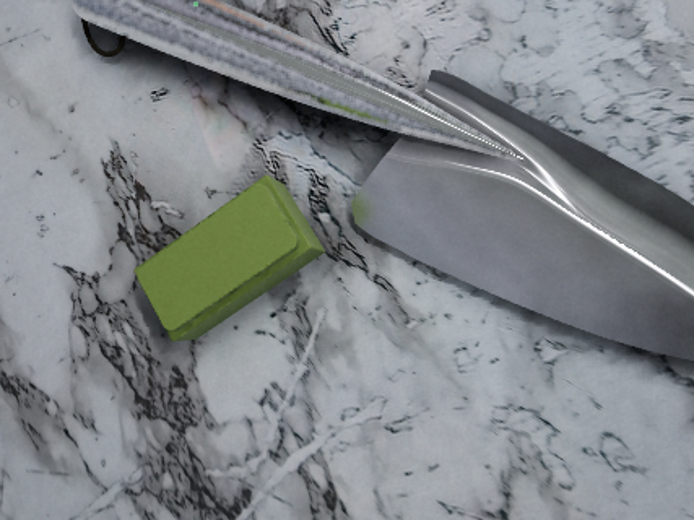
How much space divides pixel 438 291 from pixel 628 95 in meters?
0.09

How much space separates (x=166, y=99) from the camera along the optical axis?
268 millimetres

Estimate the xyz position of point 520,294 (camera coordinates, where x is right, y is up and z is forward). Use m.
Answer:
(0.058, -0.012, 0.222)

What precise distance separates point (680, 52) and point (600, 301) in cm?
8.8

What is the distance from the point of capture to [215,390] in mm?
255

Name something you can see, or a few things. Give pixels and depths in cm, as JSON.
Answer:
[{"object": "silver metal garden trowel", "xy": [464, 148], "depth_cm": 22.6}, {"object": "small green block", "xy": [216, 270], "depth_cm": 23.2}]

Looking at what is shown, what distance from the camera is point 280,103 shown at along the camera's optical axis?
256 millimetres

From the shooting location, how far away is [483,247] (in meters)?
0.22

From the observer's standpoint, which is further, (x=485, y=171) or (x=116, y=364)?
(x=116, y=364)

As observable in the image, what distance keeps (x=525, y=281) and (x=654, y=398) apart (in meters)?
0.06

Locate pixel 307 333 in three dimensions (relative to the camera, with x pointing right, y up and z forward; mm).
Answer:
(-15, -28, 247)

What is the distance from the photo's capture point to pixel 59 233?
0.28 meters

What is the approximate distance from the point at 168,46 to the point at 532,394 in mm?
183

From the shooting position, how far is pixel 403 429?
0.24 meters

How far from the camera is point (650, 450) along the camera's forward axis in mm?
217

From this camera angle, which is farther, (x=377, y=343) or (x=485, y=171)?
(x=377, y=343)

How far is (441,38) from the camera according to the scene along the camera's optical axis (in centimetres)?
24.3

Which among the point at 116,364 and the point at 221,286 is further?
the point at 116,364
